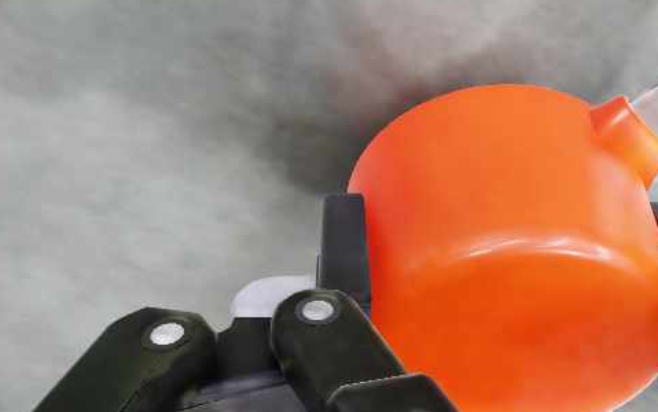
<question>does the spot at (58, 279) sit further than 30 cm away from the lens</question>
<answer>No.</answer>
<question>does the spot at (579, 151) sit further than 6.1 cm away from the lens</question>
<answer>Yes.</answer>
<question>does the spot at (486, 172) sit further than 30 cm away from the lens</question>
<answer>No.</answer>
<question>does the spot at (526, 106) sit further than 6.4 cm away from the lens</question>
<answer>Yes.</answer>
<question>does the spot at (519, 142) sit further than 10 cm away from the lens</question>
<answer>Yes.</answer>
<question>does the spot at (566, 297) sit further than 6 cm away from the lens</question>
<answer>Yes.</answer>
